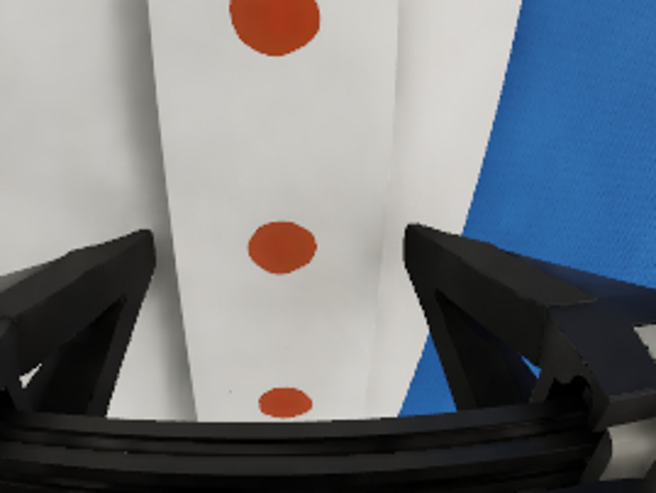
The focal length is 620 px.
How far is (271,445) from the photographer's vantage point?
0.086m

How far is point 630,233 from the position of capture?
0.694ft

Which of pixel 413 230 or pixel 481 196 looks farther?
pixel 481 196

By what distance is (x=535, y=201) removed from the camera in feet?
0.653

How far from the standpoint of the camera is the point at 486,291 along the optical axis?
0.115 m

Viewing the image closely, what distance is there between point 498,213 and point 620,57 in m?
0.064

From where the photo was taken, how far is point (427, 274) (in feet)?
0.488

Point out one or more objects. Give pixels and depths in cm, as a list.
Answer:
- white block (254, 18): 12.4 cm

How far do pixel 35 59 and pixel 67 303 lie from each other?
72 millimetres

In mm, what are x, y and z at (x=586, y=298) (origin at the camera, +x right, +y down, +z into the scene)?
(42, 10, 96)

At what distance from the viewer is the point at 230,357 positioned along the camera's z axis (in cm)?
18.0

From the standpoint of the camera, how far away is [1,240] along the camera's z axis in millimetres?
170

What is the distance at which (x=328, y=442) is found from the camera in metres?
0.087

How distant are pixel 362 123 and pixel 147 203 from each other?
0.066 metres

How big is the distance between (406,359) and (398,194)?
0.066 metres

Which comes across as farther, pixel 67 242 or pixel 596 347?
pixel 67 242

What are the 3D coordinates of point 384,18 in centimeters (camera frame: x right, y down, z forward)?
(1.3, -4.9, 12.7)
